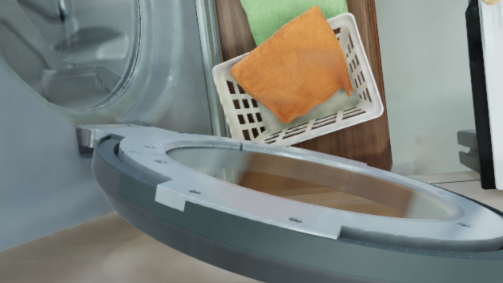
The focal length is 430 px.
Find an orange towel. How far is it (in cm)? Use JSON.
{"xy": [316, 53], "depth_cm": 40.4}
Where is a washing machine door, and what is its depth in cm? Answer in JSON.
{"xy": [226, 186], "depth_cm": 18.1}
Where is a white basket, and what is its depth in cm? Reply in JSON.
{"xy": [345, 101], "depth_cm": 45.6}
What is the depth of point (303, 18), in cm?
38.8
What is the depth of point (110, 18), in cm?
42.7
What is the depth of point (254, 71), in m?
0.422
